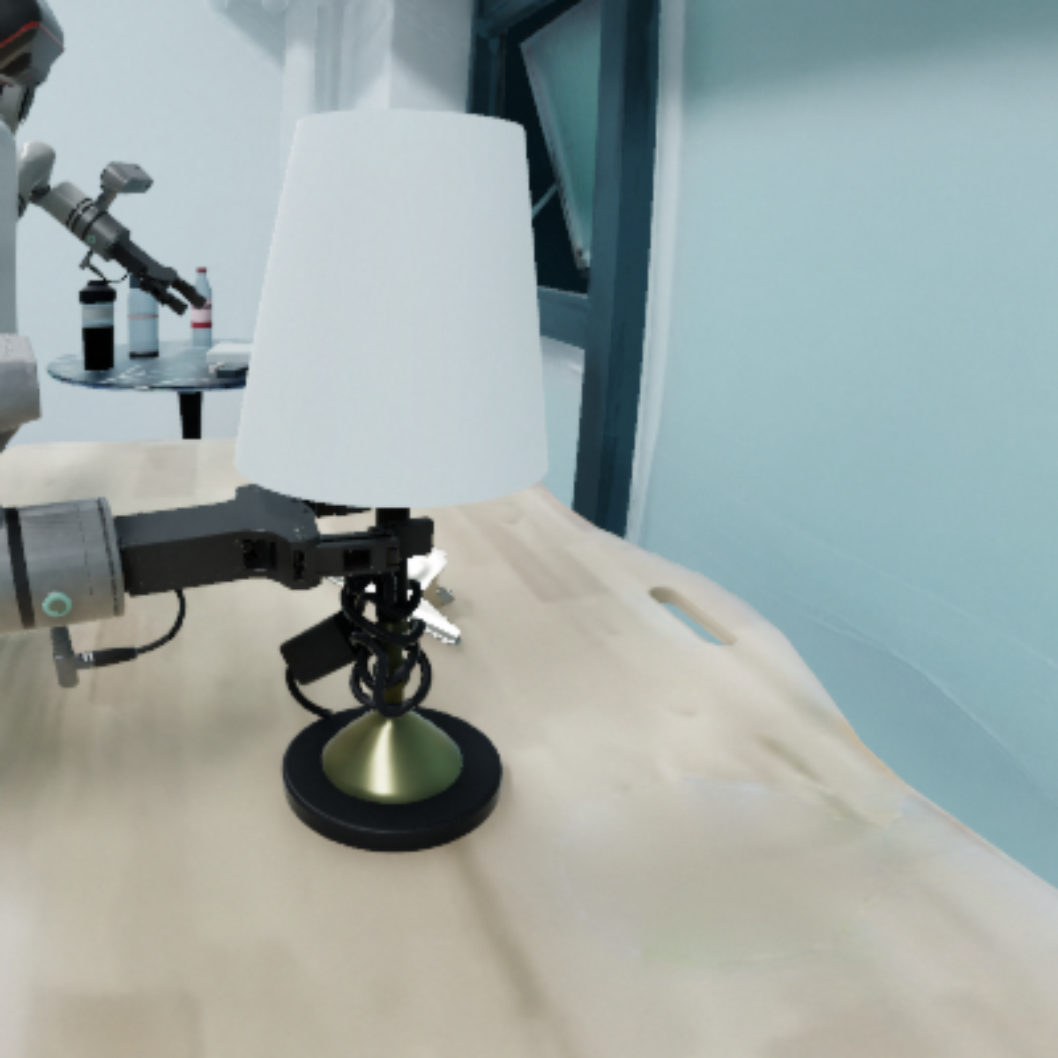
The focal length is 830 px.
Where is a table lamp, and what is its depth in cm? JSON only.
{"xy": [390, 273], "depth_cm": 34.0}
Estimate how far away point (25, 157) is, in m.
1.026
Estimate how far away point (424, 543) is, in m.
0.403
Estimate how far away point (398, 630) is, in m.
0.440
